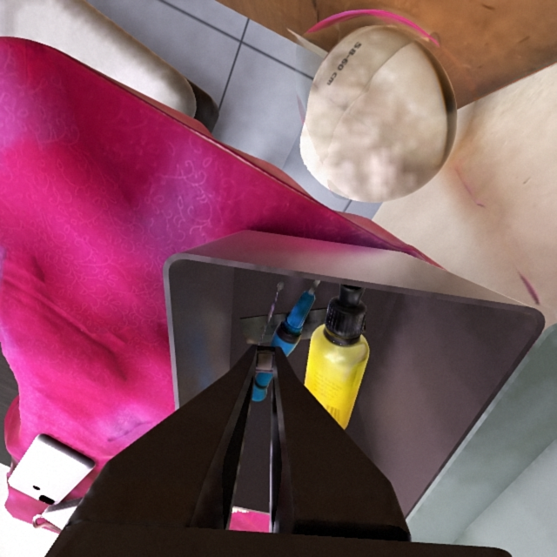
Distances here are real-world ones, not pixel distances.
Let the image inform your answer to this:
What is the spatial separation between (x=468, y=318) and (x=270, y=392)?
0.15 m

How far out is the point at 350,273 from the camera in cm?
6.7

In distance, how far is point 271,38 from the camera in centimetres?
43.4

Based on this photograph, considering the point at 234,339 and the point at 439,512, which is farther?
the point at 234,339

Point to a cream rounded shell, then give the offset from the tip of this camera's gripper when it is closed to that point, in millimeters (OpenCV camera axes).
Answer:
(371, 92), offset (118, -264, 136)

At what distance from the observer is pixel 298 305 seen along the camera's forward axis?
12.6 centimetres

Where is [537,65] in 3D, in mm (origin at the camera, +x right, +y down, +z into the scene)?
(319, -262, 256)

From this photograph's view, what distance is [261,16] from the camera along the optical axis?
0.41 m

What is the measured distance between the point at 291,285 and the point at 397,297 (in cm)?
7.0

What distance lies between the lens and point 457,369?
86 millimetres

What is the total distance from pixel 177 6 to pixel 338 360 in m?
0.73

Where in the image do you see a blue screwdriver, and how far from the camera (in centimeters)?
[285, 328], 13.1 centimeters

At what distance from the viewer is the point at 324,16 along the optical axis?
33.6 cm

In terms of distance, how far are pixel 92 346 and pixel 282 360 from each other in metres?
0.19

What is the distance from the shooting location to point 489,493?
8.8 centimetres

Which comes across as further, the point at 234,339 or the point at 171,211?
the point at 234,339

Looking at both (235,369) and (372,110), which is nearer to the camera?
(235,369)

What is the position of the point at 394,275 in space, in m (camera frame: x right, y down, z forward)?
(0.041, -0.001, 0.073)

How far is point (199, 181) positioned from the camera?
0.13 m
